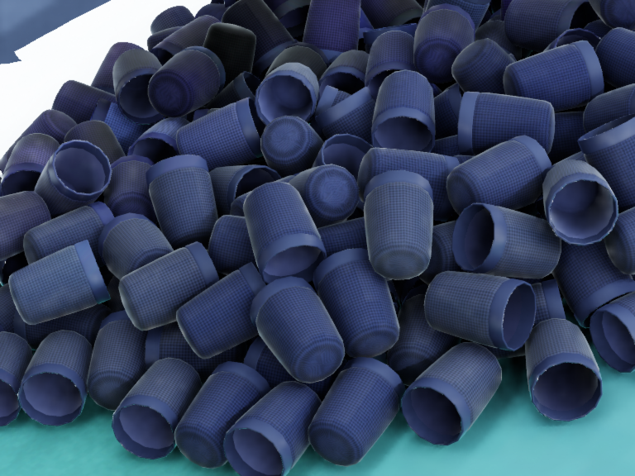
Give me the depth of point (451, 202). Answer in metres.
~0.997m.
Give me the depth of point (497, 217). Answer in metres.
~0.953m.
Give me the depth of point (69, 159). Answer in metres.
~1.106m.
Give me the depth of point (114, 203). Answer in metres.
~1.085m.
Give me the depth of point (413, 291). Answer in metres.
~1.004m.
